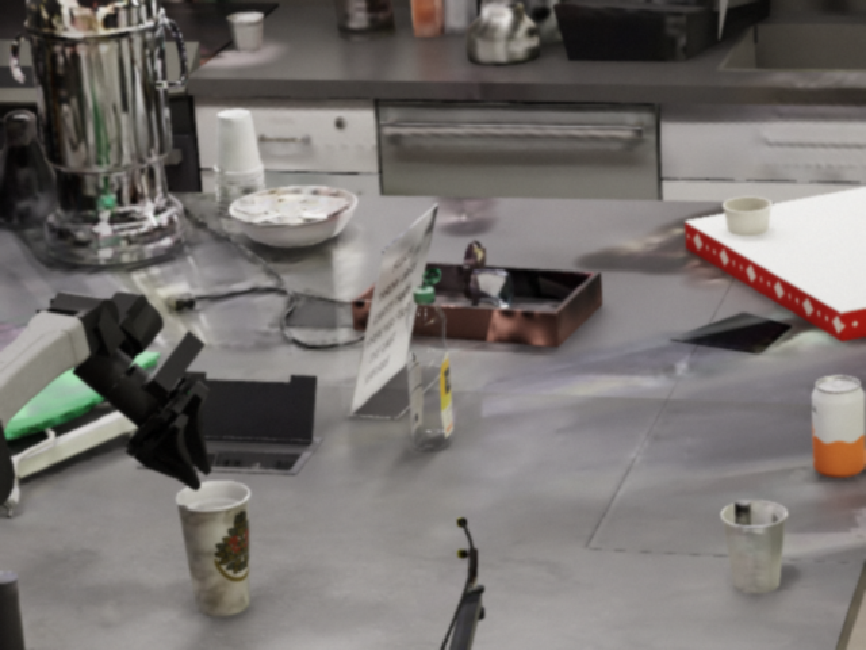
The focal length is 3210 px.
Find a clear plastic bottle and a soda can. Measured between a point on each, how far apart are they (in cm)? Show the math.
Clear plastic bottle: at (440, 432), depth: about 434.4 cm
Soda can: at (838, 428), depth: about 414.1 cm
Difference across the image: about 51.4 cm
Depth difference = 434.4 - 414.1 = 20.3 cm
Straight-line distance = sqrt(difference across the image^2 + depth difference^2) = sqrt(51.4^2 + 20.3^2) = 55.3 cm
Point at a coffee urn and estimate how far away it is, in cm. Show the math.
Location: (98, 122)
Edge pixels: (105, 35), (126, 262)
Apparent size = sqrt((126 - 105)^2 + (262 - 35)^2) = 228 px
Physical size: about 37.5 cm
Depth = focal length * physical size / apparent size = 3210 * 37.5 / 228 = 528.0 cm
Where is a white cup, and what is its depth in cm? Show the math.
Location: (754, 550)
Edge pixels: (726, 547), (783, 547)
Apparent size = 783 - 726 = 57 px
Physical size: about 6.7 cm
Depth = focal length * physical size / apparent size = 3210 * 6.7 / 57 = 377.3 cm
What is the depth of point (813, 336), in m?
4.68
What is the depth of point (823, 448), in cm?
416.0
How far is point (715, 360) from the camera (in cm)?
460.8
